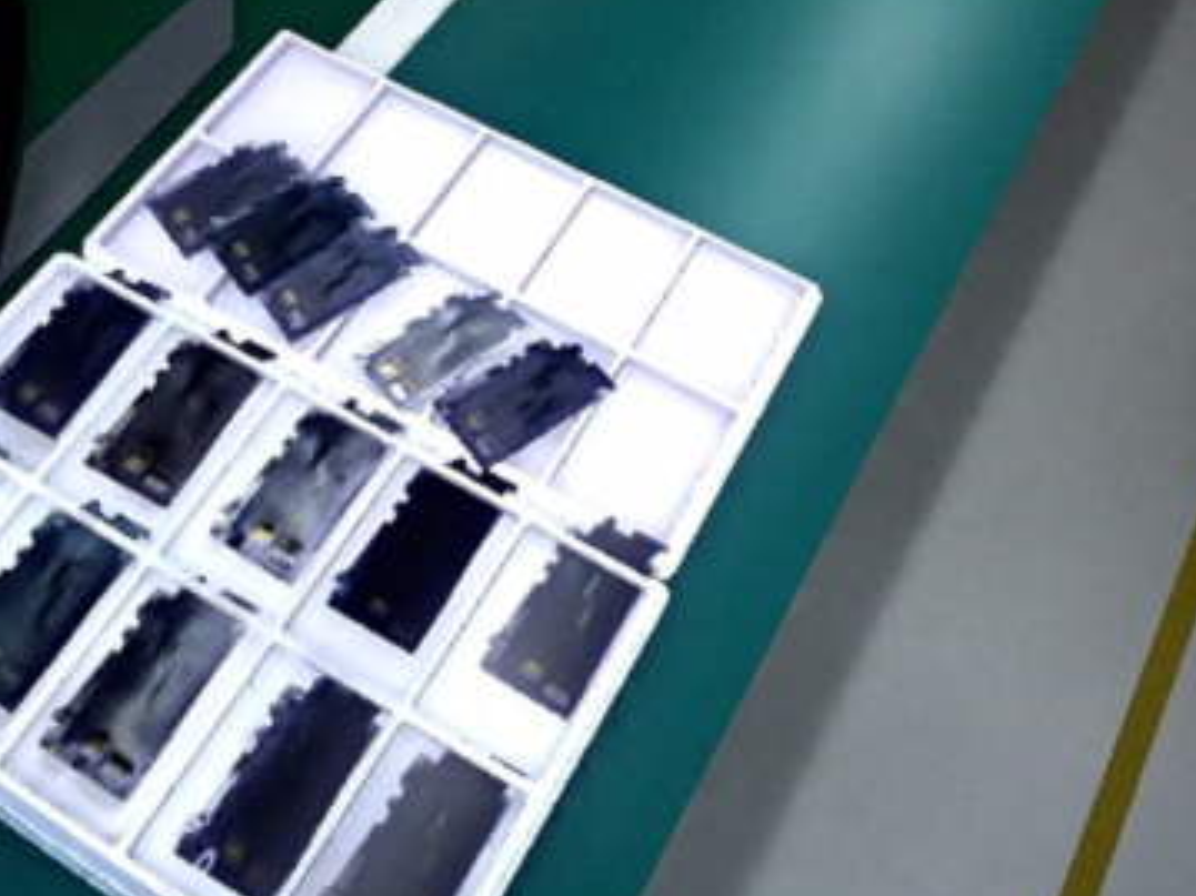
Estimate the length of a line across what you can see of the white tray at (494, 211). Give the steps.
Actual size ≈ 41.2 cm
Edges: (180, 137), (746, 436)
Size in pixels = √((746 − 180)² + (436 − 137)²) = 640 px
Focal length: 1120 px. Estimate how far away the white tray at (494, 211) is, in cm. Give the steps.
Depth = focal length × actual size ÷ size in pixels = 1120 × 41.2 ÷ 640 = 72.1 cm
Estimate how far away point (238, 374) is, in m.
0.647
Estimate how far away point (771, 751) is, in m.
1.342
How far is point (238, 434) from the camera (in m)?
0.633
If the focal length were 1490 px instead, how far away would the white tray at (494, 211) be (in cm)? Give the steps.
Depth = focal length × actual size ÷ size in pixels = 1490 × 41.2 ÷ 640 = 95.9 cm
